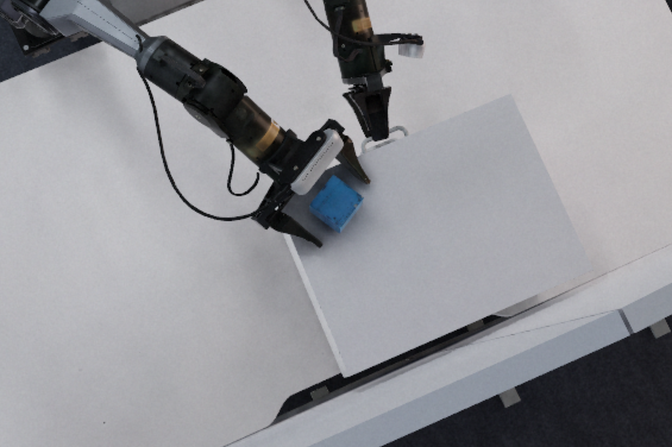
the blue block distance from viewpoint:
1.3 metres
